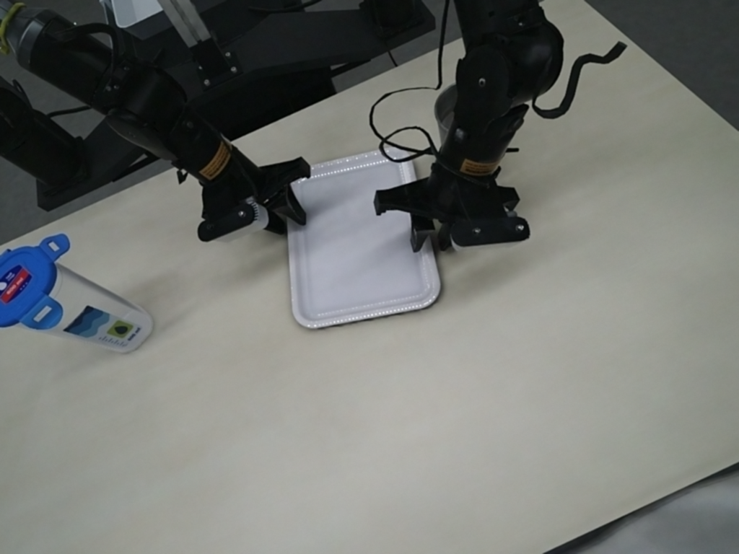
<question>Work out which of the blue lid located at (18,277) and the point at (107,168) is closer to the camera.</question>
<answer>blue lid located at (18,277)</answer>
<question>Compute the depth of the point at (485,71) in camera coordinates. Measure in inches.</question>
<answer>11.8</answer>
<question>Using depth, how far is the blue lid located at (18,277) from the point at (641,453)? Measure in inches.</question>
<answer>25.9</answer>
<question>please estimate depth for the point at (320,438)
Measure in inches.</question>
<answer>18.1</answer>
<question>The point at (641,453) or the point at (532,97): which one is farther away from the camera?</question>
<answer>point at (641,453)</answer>
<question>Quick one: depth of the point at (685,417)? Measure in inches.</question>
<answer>16.1</answer>
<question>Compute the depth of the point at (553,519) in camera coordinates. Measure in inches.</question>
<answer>15.5</answer>
